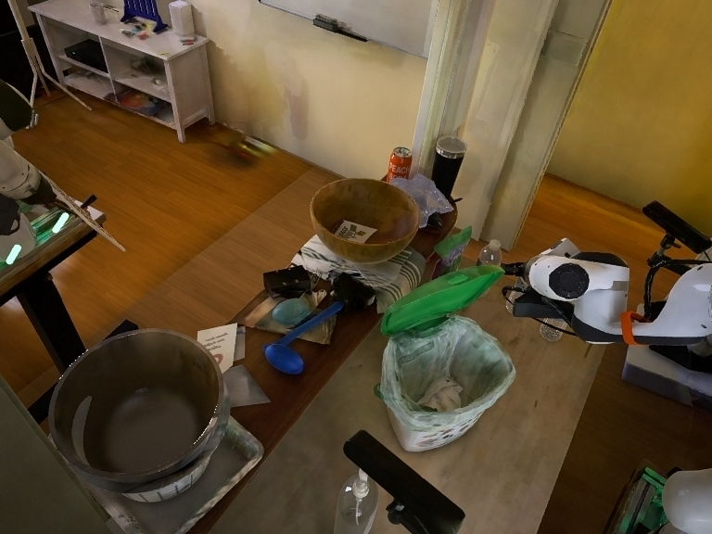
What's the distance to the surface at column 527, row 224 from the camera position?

about 321 cm

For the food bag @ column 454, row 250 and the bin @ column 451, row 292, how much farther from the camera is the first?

about 32 cm

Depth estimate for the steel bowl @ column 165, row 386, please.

about 98 cm

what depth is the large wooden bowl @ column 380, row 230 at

about 145 cm

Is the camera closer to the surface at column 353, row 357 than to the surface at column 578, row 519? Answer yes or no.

yes

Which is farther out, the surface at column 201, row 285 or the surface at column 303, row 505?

the surface at column 201, row 285

